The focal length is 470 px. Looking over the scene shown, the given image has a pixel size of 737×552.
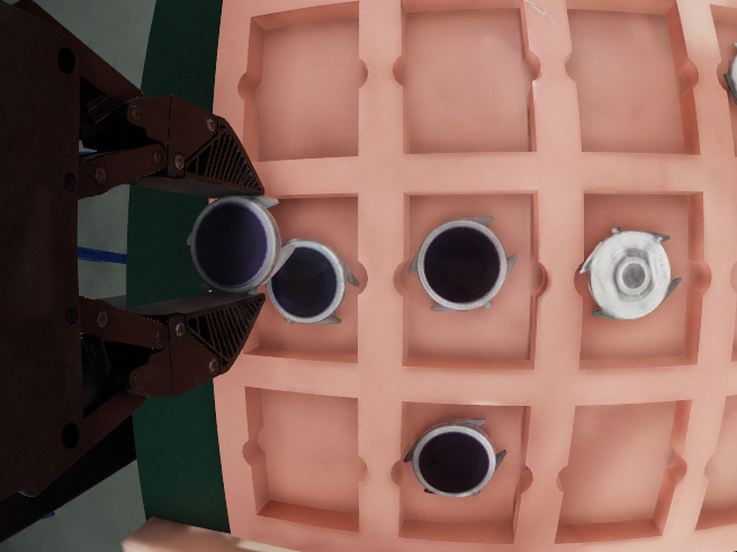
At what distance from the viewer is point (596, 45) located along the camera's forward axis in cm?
19.4

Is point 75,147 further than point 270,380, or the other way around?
point 270,380

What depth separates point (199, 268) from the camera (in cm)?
19.4

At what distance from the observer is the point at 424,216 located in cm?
22.2

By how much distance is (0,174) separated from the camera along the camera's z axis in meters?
0.06

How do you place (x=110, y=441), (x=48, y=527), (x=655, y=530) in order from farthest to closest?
1. (x=48, y=527)
2. (x=110, y=441)
3. (x=655, y=530)

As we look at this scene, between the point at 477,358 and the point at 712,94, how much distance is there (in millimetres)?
172

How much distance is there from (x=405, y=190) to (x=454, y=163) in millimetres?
25

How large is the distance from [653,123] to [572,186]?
2.43 inches

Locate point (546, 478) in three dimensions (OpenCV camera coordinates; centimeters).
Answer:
(8.4, 9.8, 19.9)

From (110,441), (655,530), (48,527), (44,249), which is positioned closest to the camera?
(44,249)

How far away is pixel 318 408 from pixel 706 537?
22.8 centimetres

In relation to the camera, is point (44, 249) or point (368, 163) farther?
point (368, 163)

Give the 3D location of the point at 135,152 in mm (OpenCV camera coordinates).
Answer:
(-62, -32, 110)

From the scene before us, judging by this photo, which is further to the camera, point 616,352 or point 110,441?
point 110,441

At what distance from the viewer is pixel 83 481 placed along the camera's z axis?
0.35 m

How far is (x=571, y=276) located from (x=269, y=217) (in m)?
0.13

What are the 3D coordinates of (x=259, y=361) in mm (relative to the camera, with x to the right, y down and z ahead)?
(-54, 43, 228)

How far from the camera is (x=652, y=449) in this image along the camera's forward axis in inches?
7.97

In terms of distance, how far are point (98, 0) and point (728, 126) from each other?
62.03 inches

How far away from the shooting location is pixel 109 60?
1.10 m

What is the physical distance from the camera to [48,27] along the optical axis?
0.197ft

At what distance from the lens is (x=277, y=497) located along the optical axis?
25.4 cm
